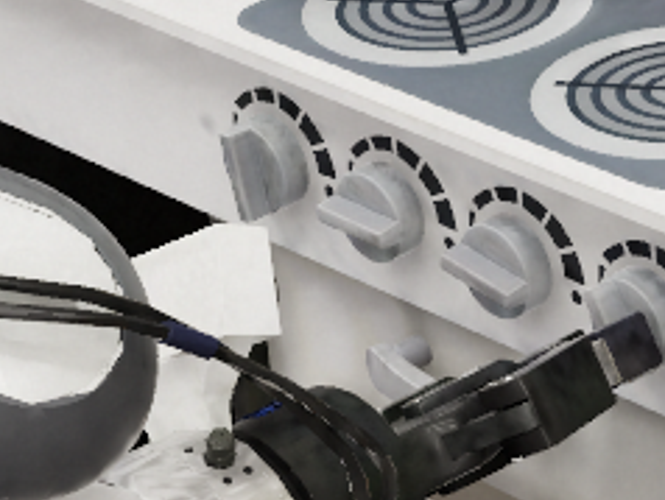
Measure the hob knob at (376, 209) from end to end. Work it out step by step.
Real size ≈ 4.0 cm
Edges: (341, 180), (419, 244)
Size in the image = sqrt((419 - 341)^2 + (244 - 180)^2) = 101 px
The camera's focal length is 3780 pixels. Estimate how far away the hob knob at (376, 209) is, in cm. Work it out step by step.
Distance from the camera = focal length * real size / size in the image = 3780 * 4.0 / 101 = 149.7 cm
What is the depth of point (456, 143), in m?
1.43
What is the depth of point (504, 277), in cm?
143.9
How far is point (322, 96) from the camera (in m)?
1.51
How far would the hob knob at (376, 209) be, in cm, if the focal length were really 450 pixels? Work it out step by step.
Distance from the camera = focal length * real size / size in the image = 450 * 4.0 / 101 = 17.8 cm
